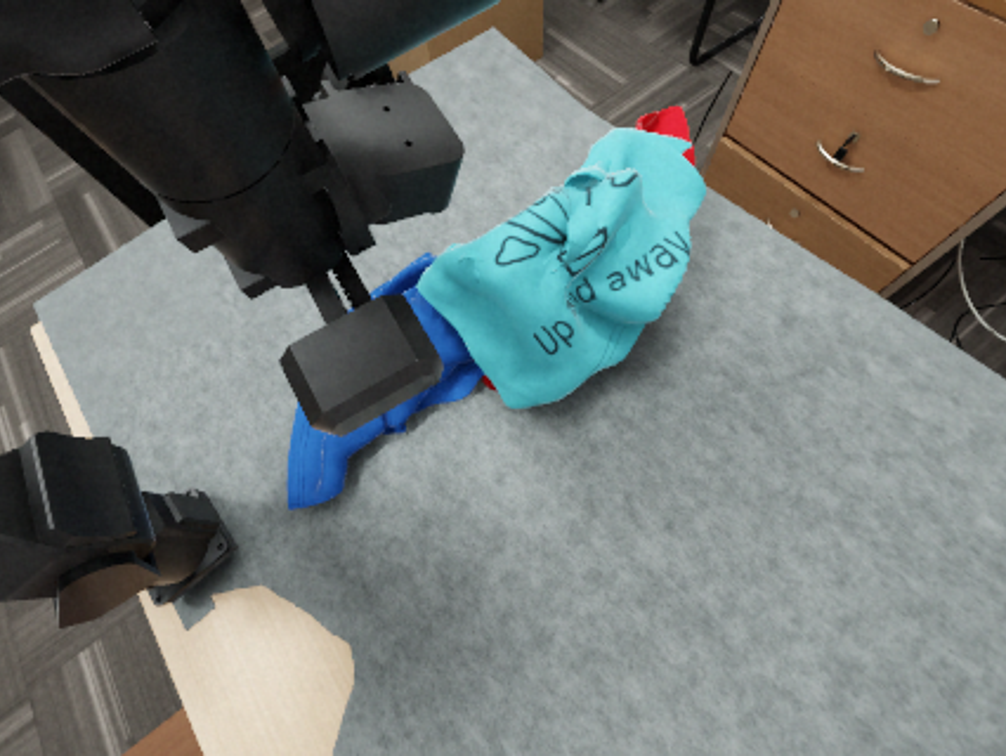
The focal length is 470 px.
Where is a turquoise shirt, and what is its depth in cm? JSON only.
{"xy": [591, 251], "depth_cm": 33.3}
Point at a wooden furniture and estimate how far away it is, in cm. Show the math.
Location: (780, 109)
Edge pixels: (741, 99), (958, 229)
Size in pixels = sqrt((958 - 741)^2 + (229 - 99)^2) = 253 px
Real size ≈ 49.7 cm
Distance from the camera = focal length * real size / size in pixels = 470 * 49.7 / 253 = 92.3 cm
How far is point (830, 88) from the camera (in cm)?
90.5
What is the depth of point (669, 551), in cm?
34.5
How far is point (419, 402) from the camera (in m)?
0.396
